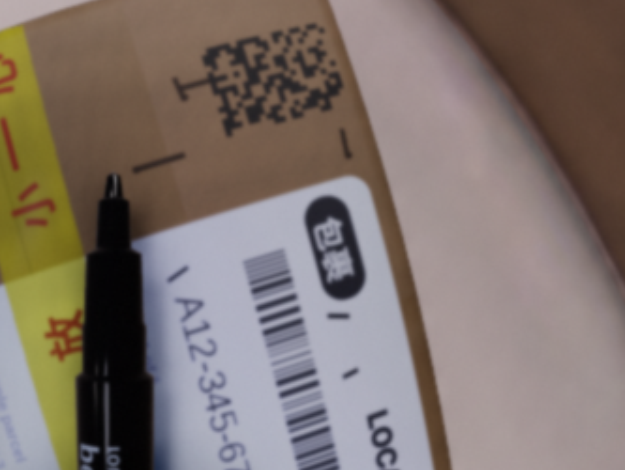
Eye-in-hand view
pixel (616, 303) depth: 26.7 centimetres
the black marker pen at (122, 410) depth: 9.7 centimetres
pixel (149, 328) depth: 11.8 centimetres
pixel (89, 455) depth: 9.6 centimetres
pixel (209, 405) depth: 11.9 centimetres
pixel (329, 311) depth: 12.8 centimetres
